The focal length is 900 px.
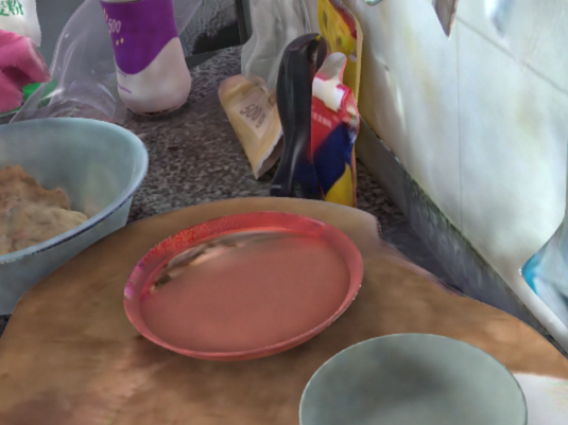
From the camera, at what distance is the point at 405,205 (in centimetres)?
89.8

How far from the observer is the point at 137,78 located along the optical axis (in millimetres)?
1149

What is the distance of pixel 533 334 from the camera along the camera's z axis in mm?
622

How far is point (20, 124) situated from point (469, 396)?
611mm

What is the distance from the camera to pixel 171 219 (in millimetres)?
809

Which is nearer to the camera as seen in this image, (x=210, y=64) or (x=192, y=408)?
(x=192, y=408)

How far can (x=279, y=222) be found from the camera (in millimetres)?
743

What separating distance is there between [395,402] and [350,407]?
0.03 meters

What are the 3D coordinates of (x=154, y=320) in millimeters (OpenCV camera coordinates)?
(-94, 79, 652)

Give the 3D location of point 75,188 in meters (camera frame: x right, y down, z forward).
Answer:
(-0.226, -0.027, 0.970)

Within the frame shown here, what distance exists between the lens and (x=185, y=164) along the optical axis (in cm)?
106.2

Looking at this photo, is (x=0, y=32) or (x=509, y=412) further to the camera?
(x=0, y=32)

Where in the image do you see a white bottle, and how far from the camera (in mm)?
(144, 7), 1101 mm

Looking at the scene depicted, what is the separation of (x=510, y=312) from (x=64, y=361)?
34.2 centimetres

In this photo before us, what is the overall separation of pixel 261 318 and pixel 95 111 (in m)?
0.68

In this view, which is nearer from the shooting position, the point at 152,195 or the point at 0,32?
the point at 0,32

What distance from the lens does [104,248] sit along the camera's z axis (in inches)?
30.94

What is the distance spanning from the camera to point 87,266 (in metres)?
0.77
